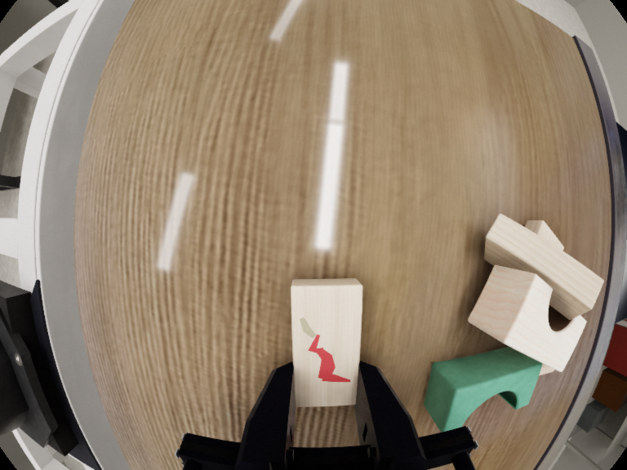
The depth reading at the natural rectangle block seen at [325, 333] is 9.7cm.
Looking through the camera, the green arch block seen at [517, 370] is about 8.8cm away.
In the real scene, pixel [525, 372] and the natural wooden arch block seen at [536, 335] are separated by 3.6cm, point to point.
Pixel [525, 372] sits 8.6cm from the camera.
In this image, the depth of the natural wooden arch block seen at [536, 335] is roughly 7.1cm.
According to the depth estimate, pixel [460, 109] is 11.1cm from the camera.
